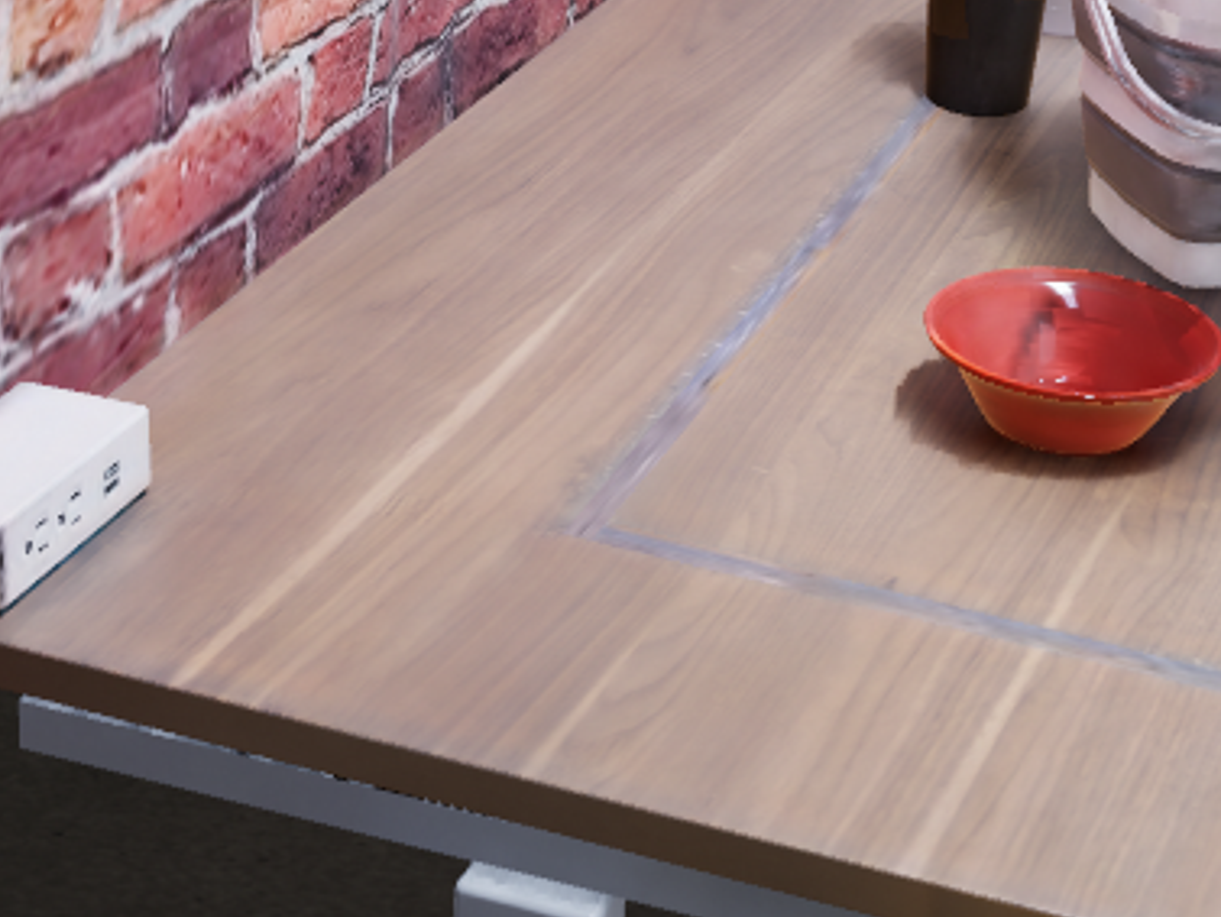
> For my lab report, what is the width of the red bowl near x=1102, y=367 in m?
Roughly 0.14 metres.
> Need the closer of the red bowl near x=1102, y=367 and the white power outlet box near x=79, y=445 to the camera.
The white power outlet box is closest.
